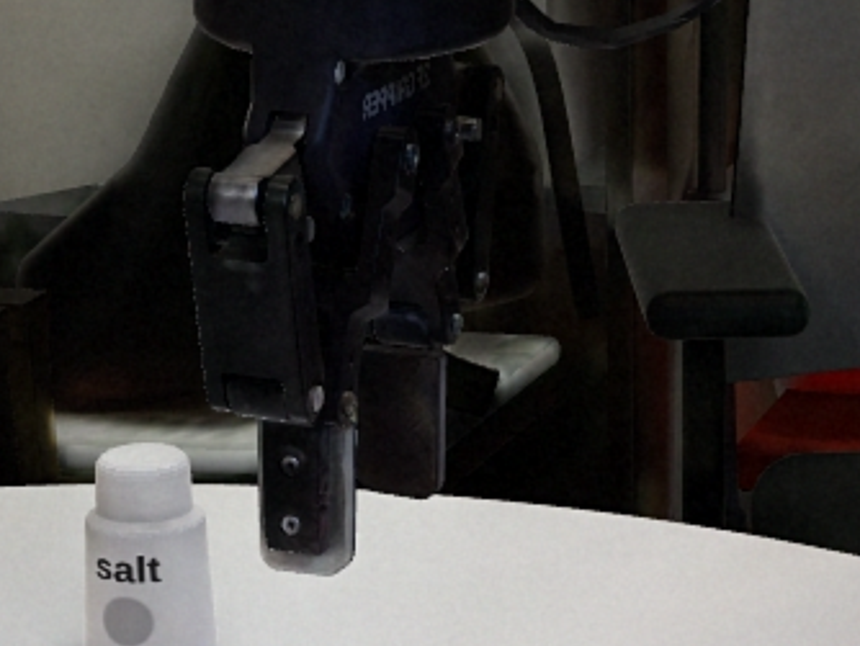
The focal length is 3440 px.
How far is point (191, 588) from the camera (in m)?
1.07
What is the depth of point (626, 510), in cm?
280.7
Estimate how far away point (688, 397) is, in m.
2.06
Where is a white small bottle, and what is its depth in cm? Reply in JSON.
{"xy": [160, 634], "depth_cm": 106.5}
